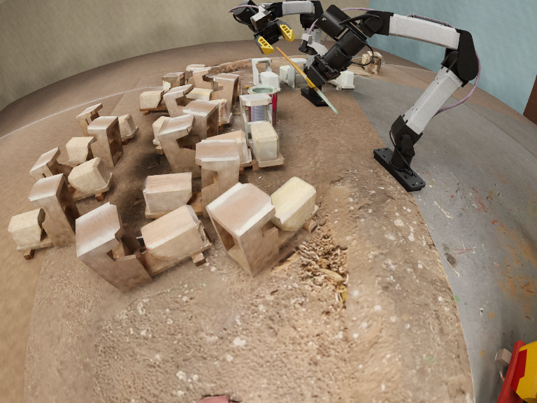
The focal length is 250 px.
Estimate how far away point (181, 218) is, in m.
0.484
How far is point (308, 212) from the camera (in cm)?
57.6
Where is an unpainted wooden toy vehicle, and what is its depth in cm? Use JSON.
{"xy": [242, 234], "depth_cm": 39.6}
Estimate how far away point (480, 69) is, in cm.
39.5
